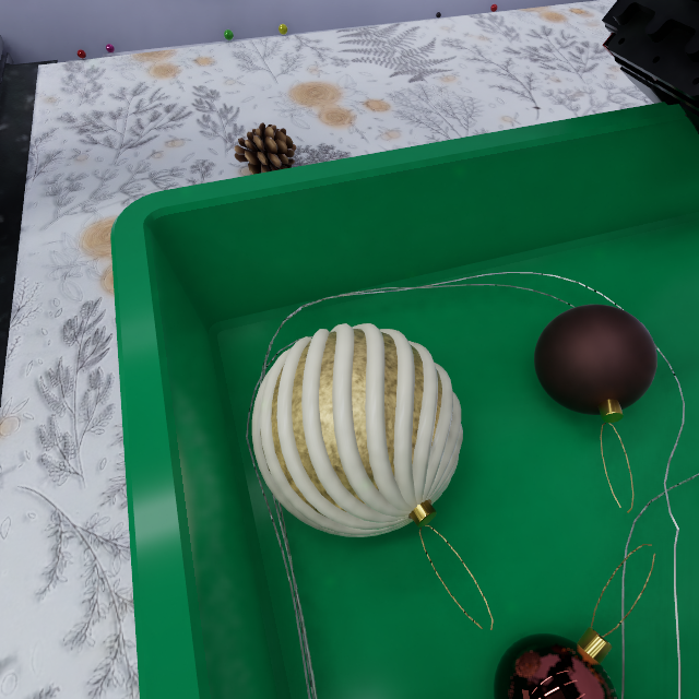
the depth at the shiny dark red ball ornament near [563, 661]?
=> 0.121 m
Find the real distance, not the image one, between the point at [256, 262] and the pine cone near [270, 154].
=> 0.166 m
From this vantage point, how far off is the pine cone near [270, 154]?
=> 0.327 m
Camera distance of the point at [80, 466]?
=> 0.226 m
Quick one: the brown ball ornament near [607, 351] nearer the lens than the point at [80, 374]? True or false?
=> true
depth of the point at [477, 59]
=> 0.473 m
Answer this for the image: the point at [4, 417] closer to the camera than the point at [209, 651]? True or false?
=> false
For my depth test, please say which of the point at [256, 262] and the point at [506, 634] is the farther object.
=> the point at [256, 262]
